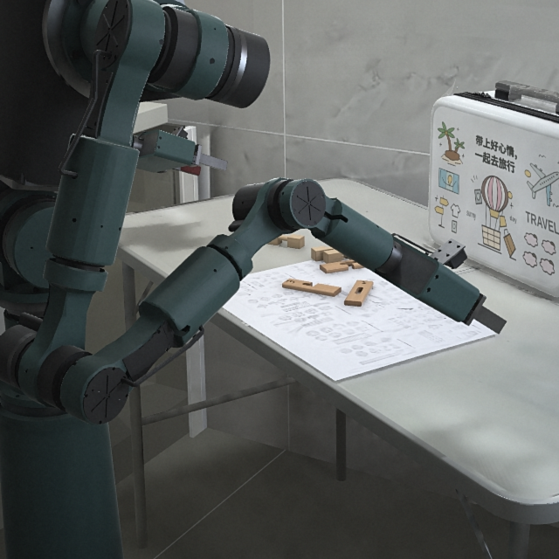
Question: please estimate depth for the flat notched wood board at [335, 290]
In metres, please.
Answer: 1.77 m or so.

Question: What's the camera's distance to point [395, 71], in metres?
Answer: The camera is 2.29 m from point [395, 71].

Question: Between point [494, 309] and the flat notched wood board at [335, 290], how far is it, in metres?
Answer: 0.25 m

